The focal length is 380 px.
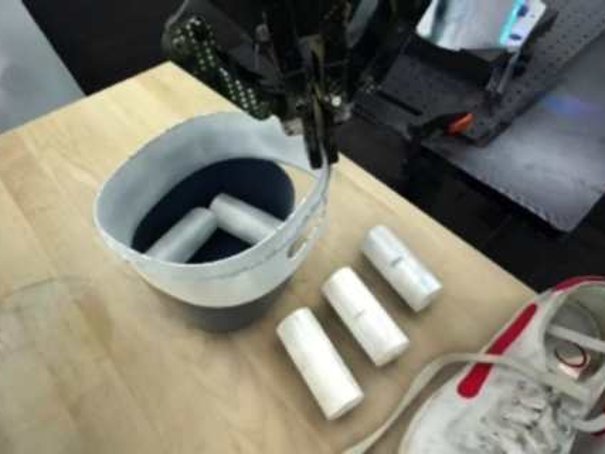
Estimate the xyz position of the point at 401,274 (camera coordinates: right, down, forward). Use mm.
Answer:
(87, 41, 329)

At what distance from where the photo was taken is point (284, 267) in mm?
208

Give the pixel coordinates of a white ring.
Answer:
(174,153)

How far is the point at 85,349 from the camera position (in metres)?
0.325

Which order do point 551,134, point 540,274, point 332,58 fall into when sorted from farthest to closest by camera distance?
point 540,274
point 551,134
point 332,58

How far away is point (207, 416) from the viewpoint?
0.292 m

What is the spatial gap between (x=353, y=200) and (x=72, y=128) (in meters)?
0.377

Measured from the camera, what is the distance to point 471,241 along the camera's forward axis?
116.4 centimetres

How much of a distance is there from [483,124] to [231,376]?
445 millimetres

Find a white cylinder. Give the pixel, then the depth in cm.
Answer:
(387,336), 29.1 cm

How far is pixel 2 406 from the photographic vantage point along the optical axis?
0.300 m

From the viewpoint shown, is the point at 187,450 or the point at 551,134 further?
the point at 551,134

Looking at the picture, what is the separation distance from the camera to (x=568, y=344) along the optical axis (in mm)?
301

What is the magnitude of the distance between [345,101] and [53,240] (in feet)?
1.147

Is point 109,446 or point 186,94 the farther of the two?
point 186,94

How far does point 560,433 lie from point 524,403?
22 millimetres

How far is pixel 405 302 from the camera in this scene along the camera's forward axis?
343 millimetres

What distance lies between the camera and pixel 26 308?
34.9 centimetres

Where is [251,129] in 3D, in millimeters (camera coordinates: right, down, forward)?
(-37, -71, 277)
